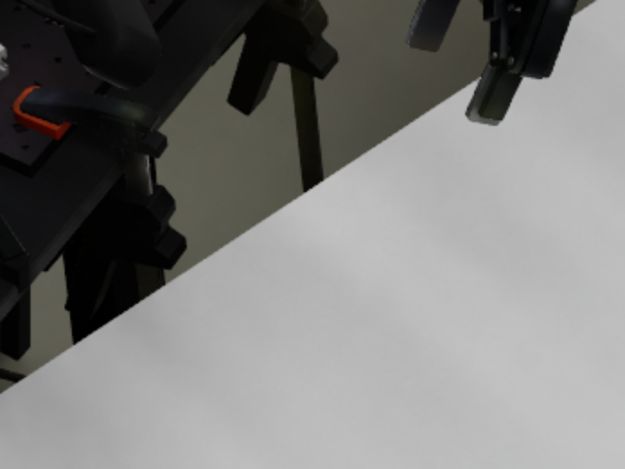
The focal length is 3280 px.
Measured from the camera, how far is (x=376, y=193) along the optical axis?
221.6cm

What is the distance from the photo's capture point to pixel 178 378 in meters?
2.12

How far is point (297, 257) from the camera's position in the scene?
7.151 ft

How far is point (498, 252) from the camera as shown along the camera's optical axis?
7.149 feet

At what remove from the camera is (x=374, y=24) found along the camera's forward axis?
3351 millimetres

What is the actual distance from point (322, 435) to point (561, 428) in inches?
5.95

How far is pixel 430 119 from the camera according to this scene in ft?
7.41

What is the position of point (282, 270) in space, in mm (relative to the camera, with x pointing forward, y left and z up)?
(2173, 20, -24)

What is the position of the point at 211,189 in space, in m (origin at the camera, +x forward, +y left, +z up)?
(3.207, 0.099, 0.044)

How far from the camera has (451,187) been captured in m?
2.22

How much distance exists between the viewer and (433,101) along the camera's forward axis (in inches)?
129.05

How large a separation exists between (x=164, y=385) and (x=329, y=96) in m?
1.20

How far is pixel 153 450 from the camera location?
6.815 feet

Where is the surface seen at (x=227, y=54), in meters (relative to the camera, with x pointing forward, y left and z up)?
(3.327, 0.087, 0.182)
